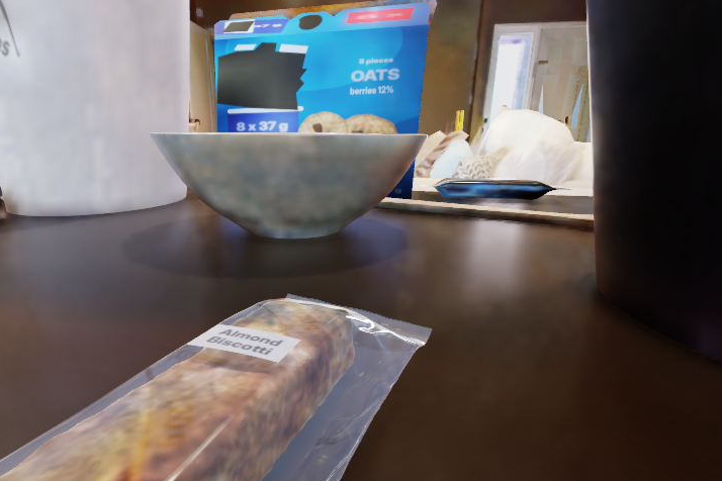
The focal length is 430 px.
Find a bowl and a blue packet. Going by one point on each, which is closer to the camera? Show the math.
Bowl: pixel (256, 182), depth ≈ 21.0 cm
Blue packet: pixel (526, 188), depth ≈ 39.6 cm
Compare the depths: 21.0 < 39.6
Answer: bowl
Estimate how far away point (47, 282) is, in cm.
18.4
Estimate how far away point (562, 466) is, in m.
0.084
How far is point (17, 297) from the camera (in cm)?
16.7
